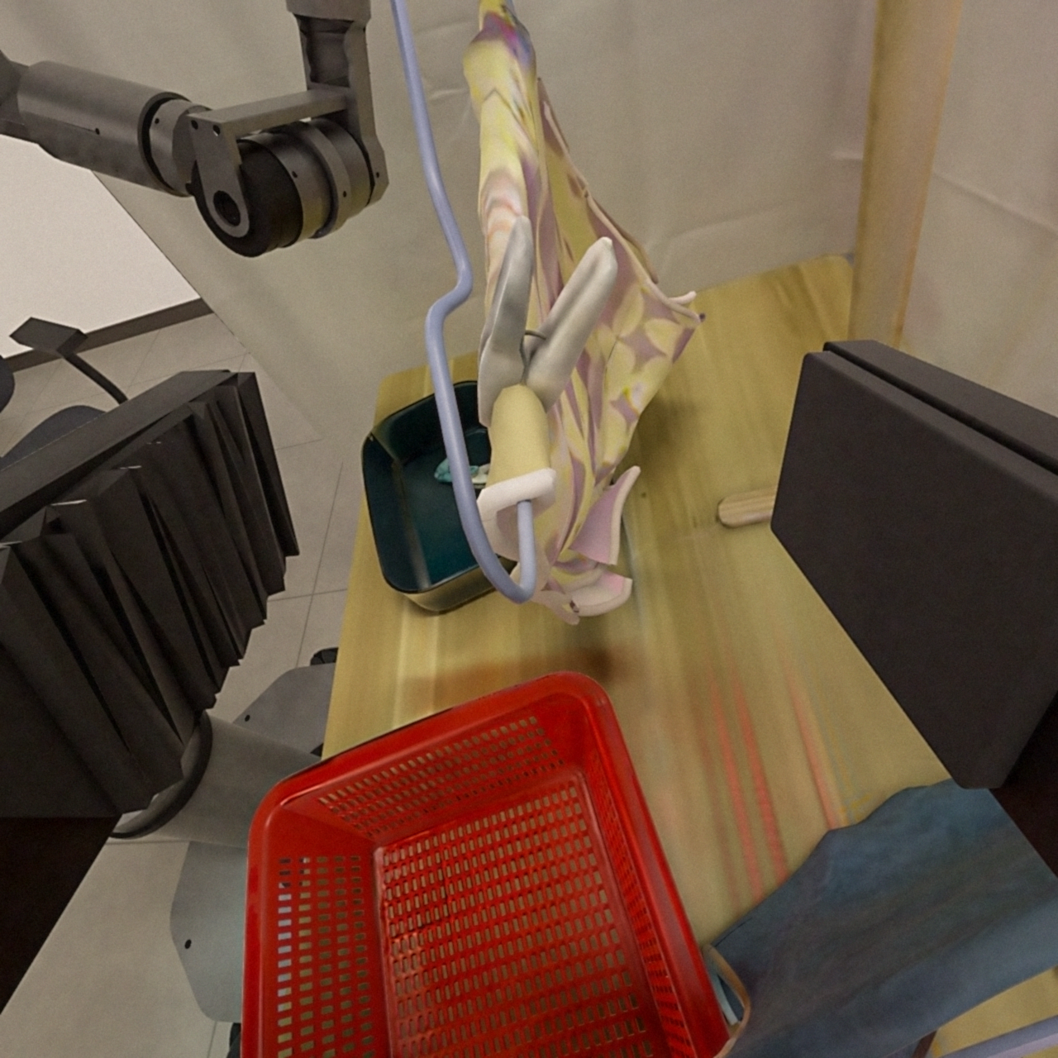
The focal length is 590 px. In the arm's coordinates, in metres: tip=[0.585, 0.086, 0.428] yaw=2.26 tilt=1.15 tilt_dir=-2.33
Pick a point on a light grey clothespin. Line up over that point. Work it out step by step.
Light grey clothespin: pixel (555, 342)
Spot straight below the gripper: (699, 827)
Offset right in the image ~ 0.000 m
Offset up in the image ~ 0.062 m
Image right, in the arm's axes = (cos(yaw), sin(yaw)) = (cos(2.26), sin(2.26)) = (-0.636, 0.772)
Image up, in the arm's axes = (-sin(yaw), cos(yaw)) = (-0.772, -0.636)
Move = offset right * image right + offset up * image up = 0.000 * (-0.636, 0.772) + 0.062 * (-0.772, -0.636) = (-0.048, -0.039) m
New position = tip + move = (0.585, 0.086) + (-0.048, -0.039) = (0.537, 0.047) m
Length of the move = sqrt((-0.048)**2 + (-0.039)**2) = 0.062 m
Lined up before the move (within 0.02 m)? 0.062 >= 0.02, so no
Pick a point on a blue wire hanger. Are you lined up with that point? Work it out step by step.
Blue wire hanger: pixel (453, 424)
Spot straight below the gripper: (699, 827)
Offset right in the image ~ -0.017 m
Offset up in the image ~ 0.022 m
Image right, in the arm's axes = (cos(yaw), sin(yaw)) = (cos(2.26), sin(2.26)) = (-0.636, 0.772)
Image up, in the arm's axes = (-sin(yaw), cos(yaw)) = (-0.772, -0.636)
Move = offset right * image right + offset up * image up = -0.017 * (-0.636, 0.772) + 0.022 * (-0.772, -0.636) = (-0.006, -0.027) m
New position = tip + move = (0.585, 0.086) + (-0.006, -0.027) = (0.579, 0.059) m
Length of the move = sqrt((-0.006)**2 + (-0.027)**2) = 0.028 m
Lined up (within 0.02 m)? 0.028 >= 0.02, so no
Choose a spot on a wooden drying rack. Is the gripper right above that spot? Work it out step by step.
Wooden drying rack: pixel (917, 77)
Spot straight below the gripper: (699, 827)
Offset right in the image ~ 0.159 m
Offset up in the image ~ 0.247 m
Image right, in the arm's axes = (cos(yaw), sin(yaw)) = (cos(2.26), sin(2.26)) = (-0.636, 0.772)
Image up, in the arm's axes = (-sin(yaw), cos(yaw)) = (-0.772, -0.636)
Move = offset right * image right + offset up * image up = 0.159 * (-0.636, 0.772) + 0.247 * (-0.772, -0.636) = (-0.292, -0.034) m
New position = tip + move = (0.585, 0.086) + (-0.292, -0.034) = (0.293, 0.052) m
Length of the move = sqrt((-0.292)**2 + (-0.034)**2) = 0.294 m
Lined up (within 0.02 m)? 0.294 >= 0.02, so no
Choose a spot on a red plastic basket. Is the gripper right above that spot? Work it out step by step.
Red plastic basket: pixel (571, 717)
Spot straight below the gripper: (699, 827)
Offset right in the image ~ -0.070 m
Offset up in the image ~ 0.066 m
Image right, in the arm's axes = (cos(yaw), sin(yaw)) = (cos(2.26), sin(2.26)) = (-0.636, 0.772)
Image up, in the arm's axes = (-sin(yaw), cos(yaw)) = (-0.772, -0.636)
Move = offset right * image right + offset up * image up = -0.070 * (-0.636, 0.772) + 0.066 * (-0.772, -0.636) = (-0.006, -0.096) m
New position = tip + move = (0.585, 0.086) + (-0.006, -0.096) = (0.579, -0.010) m
Length of the move = sqrt((-0.006)**2 + (-0.096)**2) = 0.096 m
Lined up (within 0.02 m)? 0.096 >= 0.02, so no
